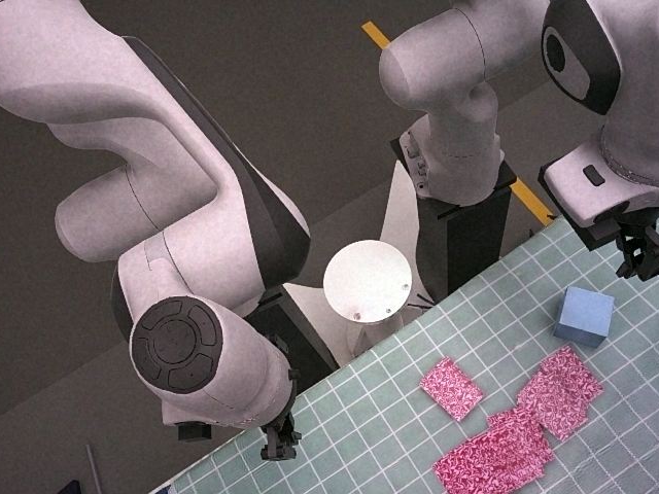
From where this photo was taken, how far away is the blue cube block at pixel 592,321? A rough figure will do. Approx. 84 cm.
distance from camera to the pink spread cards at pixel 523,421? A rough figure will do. Approx. 86 cm.
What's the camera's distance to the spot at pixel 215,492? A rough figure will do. Approx. 91 cm.
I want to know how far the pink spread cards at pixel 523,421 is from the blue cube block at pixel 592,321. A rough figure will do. Approx. 19 cm.
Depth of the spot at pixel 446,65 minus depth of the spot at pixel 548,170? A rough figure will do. Approx. 22 cm.
